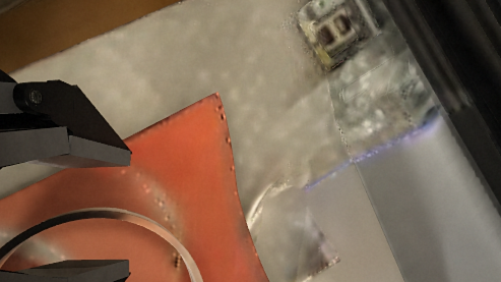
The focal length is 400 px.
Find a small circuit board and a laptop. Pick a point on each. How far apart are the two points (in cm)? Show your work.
Small circuit board: pixel (335, 16), depth ≈ 24.1 cm
Laptop: pixel (486, 15), depth ≈ 18.5 cm
Gap in the image plane ≈ 6.8 cm
Depth gap = 24.1 - 18.5 = 5.6 cm
Straight-line distance = sqrt(gap in the image plane^2 + depth gap^2) = sqrt(6.8^2 + 5.6^2) = 8.8 cm
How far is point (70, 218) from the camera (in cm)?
17.2
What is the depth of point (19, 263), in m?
0.184
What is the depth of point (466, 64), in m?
0.204
